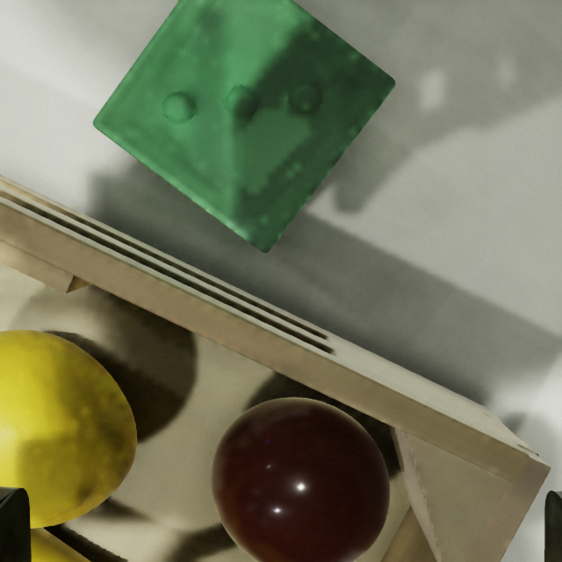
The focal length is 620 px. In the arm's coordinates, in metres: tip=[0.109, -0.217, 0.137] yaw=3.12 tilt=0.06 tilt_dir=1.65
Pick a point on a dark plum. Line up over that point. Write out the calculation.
Dark plum: at (270, 487)
Where the gripper would land: (281, 360)
Gap right in the picture ~ -0.003 m
Gap up in the picture ~ -0.026 m
Picture right, in the arm's axes = (cos(yaw), sin(yaw)) = (cos(3.12), sin(3.12)) = (-1.000, 0.022)
Picture up, in the arm's axes = (-sin(yaw), cos(yaw)) = (-0.022, -1.000)
Move = gap right * picture right + gap up * picture up = -0.003 * (-1.000, 0.022) + (-0.026) * (-0.022, -1.000) = (0.004, 0.026) m
Target = tip + move = (0.109, -0.217) + (0.004, 0.026) = (0.113, -0.191) m
Length of the move = sqrt(0.004**2 + 0.026**2) = 0.026 m
Already lined up (within 0.02 m)? 0.026 >= 0.02, so no
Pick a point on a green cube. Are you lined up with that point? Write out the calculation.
Green cube: at (228, 103)
Where the gripper would land: (281, 360)
Gap right in the picture ~ -0.014 m
Gap up in the picture ~ 0.075 m
Picture right, in the arm's axes = (cos(yaw), sin(yaw)) = (cos(3.12), sin(3.12)) = (-1.000, 0.022)
Picture up, in the arm's axes = (-sin(yaw), cos(yaw)) = (-0.022, -1.000)
Move = gap right * picture right + gap up * picture up = -0.014 * (-1.000, 0.022) + 0.075 * (-0.022, -1.000) = (0.012, -0.075) m
Target = tip + move = (0.109, -0.217) + (0.012, -0.075) = (0.121, -0.292) m
Length of the move = sqrt(0.012**2 + (-0.075)**2) = 0.076 m
Lined up (within 0.02 m)? 0.076 >= 0.02, so no
